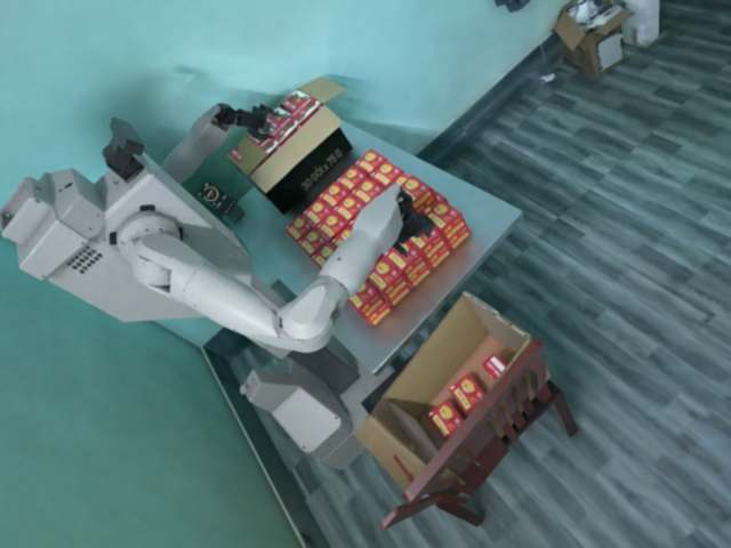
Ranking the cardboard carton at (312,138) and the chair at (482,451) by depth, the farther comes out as the cardboard carton.
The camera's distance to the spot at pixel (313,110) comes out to 2.1 m.
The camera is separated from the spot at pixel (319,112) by 2.1 m.
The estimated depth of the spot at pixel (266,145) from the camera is 2.1 m.
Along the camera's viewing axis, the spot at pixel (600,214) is 2.5 m out.
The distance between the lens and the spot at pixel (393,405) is 1.7 m.
